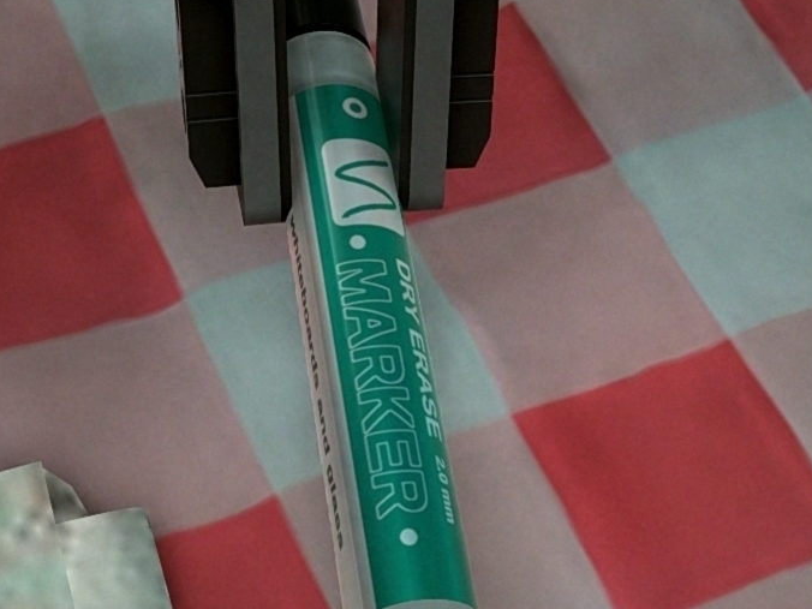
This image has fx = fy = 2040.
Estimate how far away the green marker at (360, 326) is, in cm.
26.8
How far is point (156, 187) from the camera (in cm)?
34.8
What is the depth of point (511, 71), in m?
0.373
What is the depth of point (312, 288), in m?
0.272
